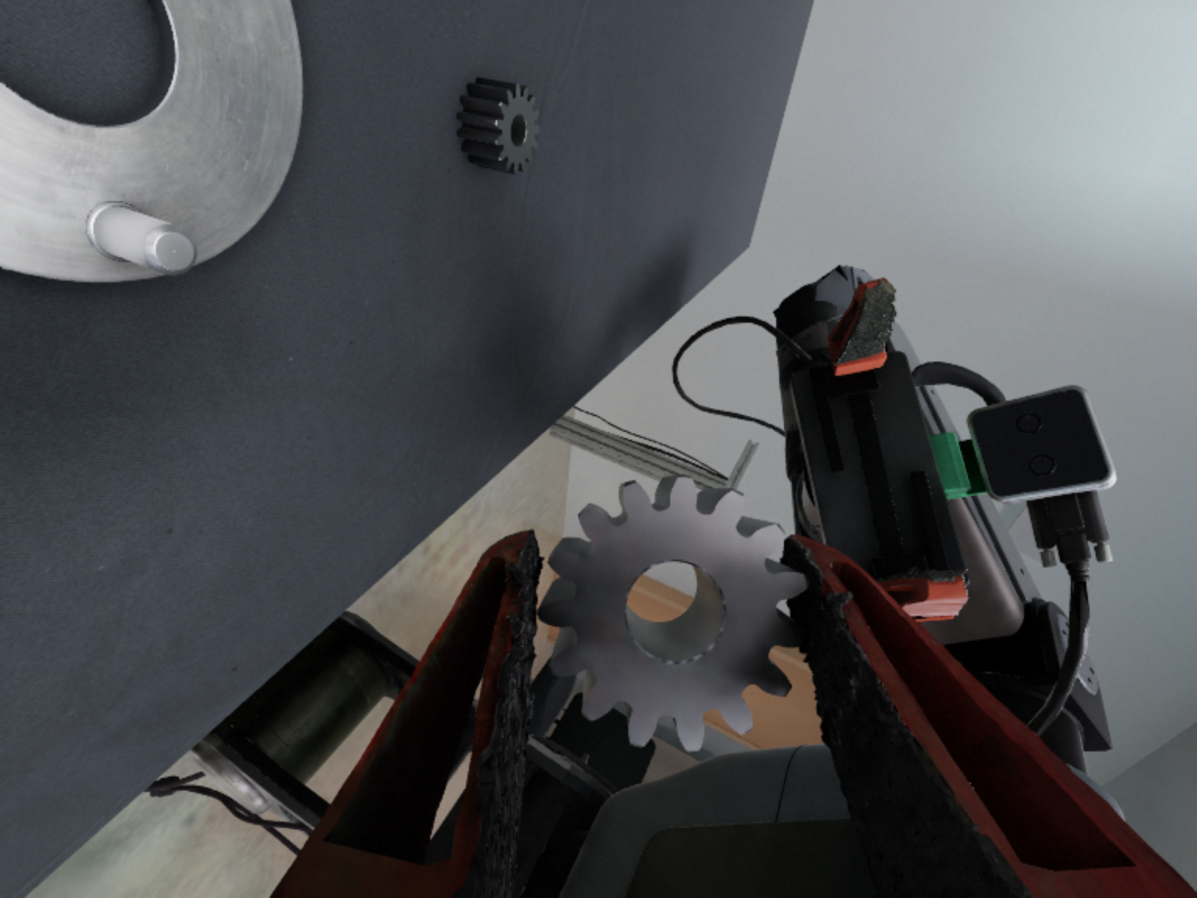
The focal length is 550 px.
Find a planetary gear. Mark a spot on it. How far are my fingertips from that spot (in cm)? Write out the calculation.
Where the fingertips would meet: pixel (660, 565), depth ≈ 10.2 cm
Planetary gear: pixel (736, 596), depth ≈ 8.5 cm
Forward = object depth - fingertip depth = 8.5 - 10.2 = -1.7 cm
Right of the fingertips ≈ 1.0 cm
Down from the fingertips ≈ 0.1 cm
Straight-line distance = √(forward² + right² + down²) = √((-1.7)² + 1.0² + 0.1²) = 2.0 cm
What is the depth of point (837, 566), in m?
0.090
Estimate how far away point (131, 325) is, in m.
0.187
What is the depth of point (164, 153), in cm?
17.2
